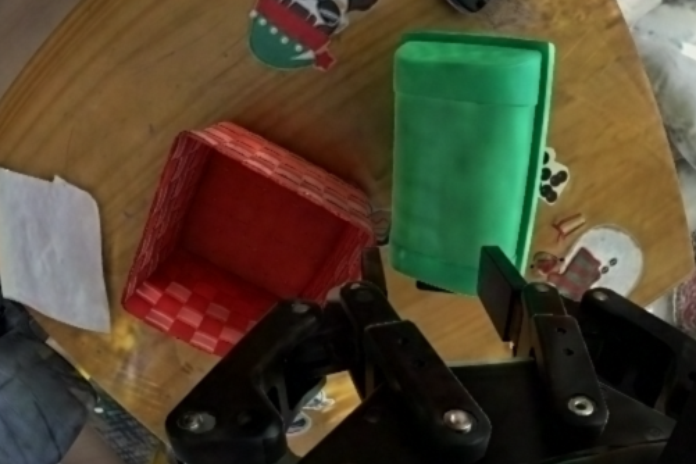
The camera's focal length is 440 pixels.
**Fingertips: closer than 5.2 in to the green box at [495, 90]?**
yes

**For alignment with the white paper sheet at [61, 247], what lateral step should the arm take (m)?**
I'd say 0.294 m left.

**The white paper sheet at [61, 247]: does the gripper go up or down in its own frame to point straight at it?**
It's down in the gripper's frame.

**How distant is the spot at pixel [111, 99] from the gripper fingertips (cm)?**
26.9 cm.

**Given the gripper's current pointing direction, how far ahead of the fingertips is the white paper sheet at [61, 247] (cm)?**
15.7 cm along the approach axis.

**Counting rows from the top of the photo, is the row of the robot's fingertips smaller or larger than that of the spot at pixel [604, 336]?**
The row number is smaller for the robot's fingertips.

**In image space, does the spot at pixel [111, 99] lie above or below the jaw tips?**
In the 2D image, the spot at pixel [111, 99] is above the jaw tips.

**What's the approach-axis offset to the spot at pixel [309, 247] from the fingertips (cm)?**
The spot at pixel [309, 247] is 15.5 cm ahead.

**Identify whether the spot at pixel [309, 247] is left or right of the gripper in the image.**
I'm going with left.

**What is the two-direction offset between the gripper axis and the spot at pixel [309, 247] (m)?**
It's 0.064 m left and 0.054 m down.

